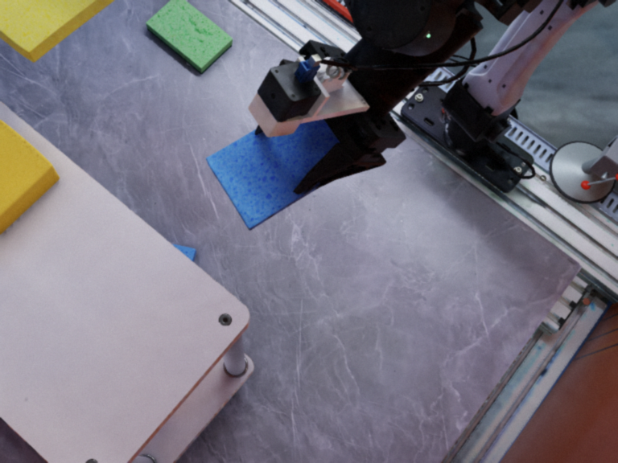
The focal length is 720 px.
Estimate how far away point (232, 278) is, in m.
0.986
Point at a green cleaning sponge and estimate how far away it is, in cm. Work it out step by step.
Pixel: (189, 32)
Edge pixels: (160, 9), (218, 57)
Size in the image = √((218 - 160)² + (57 - 9)²) = 75 px
Physical size ≈ 11.7 cm
Distance from the camera = focal length × physical size / size in the image = 720 × 11.7 / 75 = 112.3 cm
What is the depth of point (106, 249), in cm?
63.2
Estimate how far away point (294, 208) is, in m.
1.024
